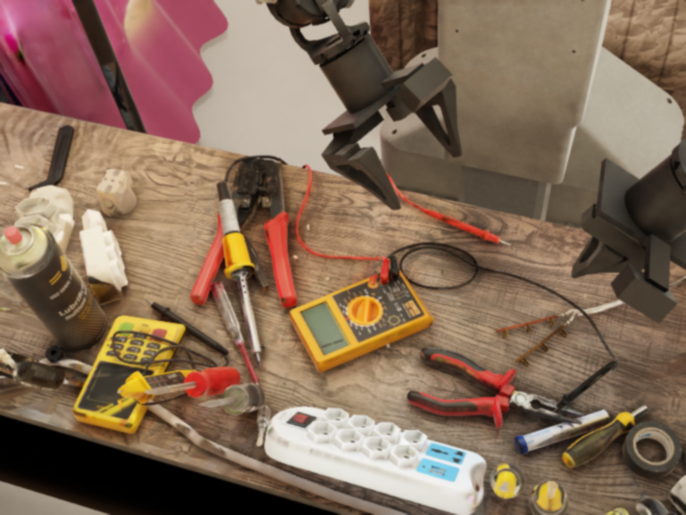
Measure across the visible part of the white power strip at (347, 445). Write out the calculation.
Actual span ≈ 19.9 cm
Endpoints: (269, 422), (484, 486)
Span in the image = √((484 - 269)² + (486 - 422)²) = 224 px
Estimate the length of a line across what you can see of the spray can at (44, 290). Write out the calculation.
Actual span ≈ 5.6 cm
Endpoints: (26, 303), (75, 270)
Span in the image = √((75 - 26)² + (303 - 270)²) = 59 px
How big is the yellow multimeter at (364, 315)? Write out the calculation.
Actual span ≈ 12.7 cm
Endpoints: (305, 348), (413, 289)
Span in the image = √((413 - 305)² + (348 - 289)²) = 123 px
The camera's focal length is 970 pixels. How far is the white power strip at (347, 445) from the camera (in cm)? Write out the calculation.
Depth = focal length × actual span / span in the image = 970 × 19.9 / 224 = 86.2 cm
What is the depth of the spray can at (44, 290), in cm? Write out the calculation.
Depth = focal length × actual span / span in the image = 970 × 5.6 / 59 = 92.1 cm
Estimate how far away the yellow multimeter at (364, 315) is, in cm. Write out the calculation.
Depth = focal length × actual span / span in the image = 970 × 12.7 / 123 = 100.2 cm
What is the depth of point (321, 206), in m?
1.084
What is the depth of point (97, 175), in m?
1.130
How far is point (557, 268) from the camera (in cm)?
101.8
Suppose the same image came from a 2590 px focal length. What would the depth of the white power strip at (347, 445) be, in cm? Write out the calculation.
Depth = focal length × actual span / span in the image = 2590 × 19.9 / 224 = 230.1 cm
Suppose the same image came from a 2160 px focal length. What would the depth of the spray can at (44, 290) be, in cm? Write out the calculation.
Depth = focal length × actual span / span in the image = 2160 × 5.6 / 59 = 205.0 cm
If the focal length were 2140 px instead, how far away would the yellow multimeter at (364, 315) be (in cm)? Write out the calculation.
Depth = focal length × actual span / span in the image = 2140 × 12.7 / 123 = 221.0 cm
